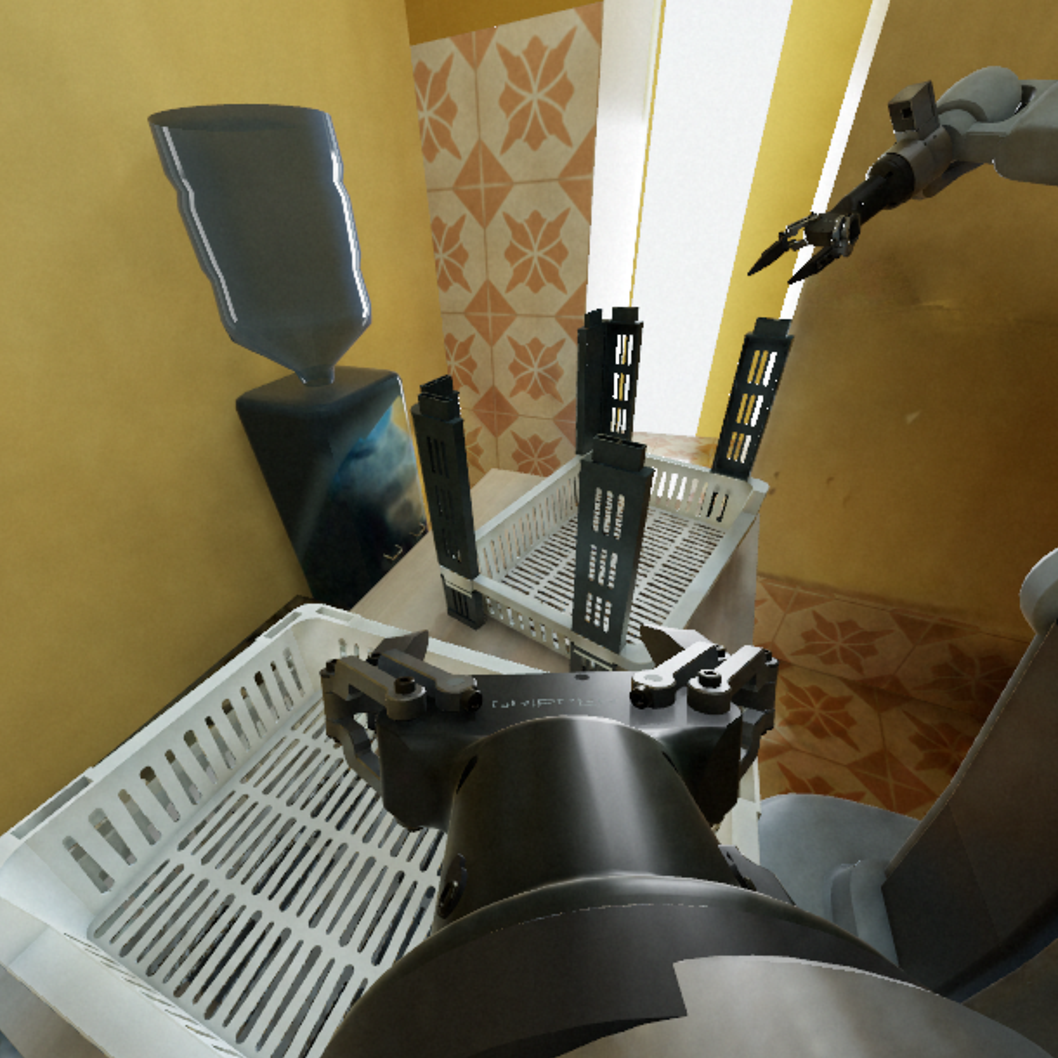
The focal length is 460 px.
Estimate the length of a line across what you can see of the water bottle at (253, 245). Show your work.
Physical span ≈ 26.1 cm
Edge pixels: (197, 262), (353, 215)
Span in pixels = √((353 − 197)² + (262 − 215)²) = 163 px
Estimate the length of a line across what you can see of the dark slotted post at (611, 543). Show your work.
Physical span ≈ 5.7 cm
Edge pixels: (576, 537), (641, 549)
Span in pixels = √((641 − 576)² + (549 − 537)²) = 66 px
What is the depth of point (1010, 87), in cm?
58.5
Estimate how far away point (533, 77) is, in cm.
106.0
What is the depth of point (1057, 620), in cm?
38.6
